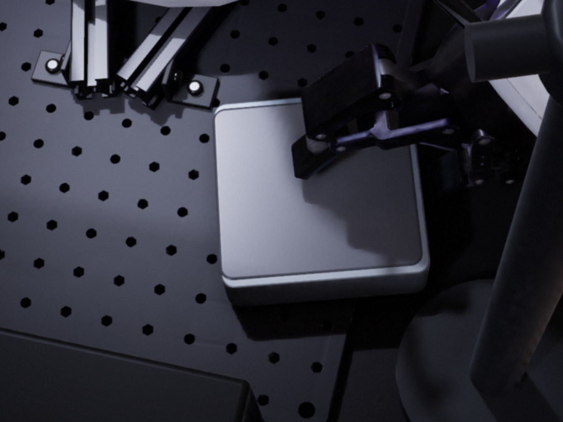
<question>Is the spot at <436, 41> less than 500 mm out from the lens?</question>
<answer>no</answer>
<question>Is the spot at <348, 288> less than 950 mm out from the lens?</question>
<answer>yes</answer>
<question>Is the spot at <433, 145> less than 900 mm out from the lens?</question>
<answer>yes</answer>
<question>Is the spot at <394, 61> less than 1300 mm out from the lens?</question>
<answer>yes</answer>
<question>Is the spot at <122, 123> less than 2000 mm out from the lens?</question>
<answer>yes</answer>
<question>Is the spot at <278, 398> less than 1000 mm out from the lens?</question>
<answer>yes</answer>
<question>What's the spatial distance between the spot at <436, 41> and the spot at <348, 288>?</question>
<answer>approximately 192 mm</answer>
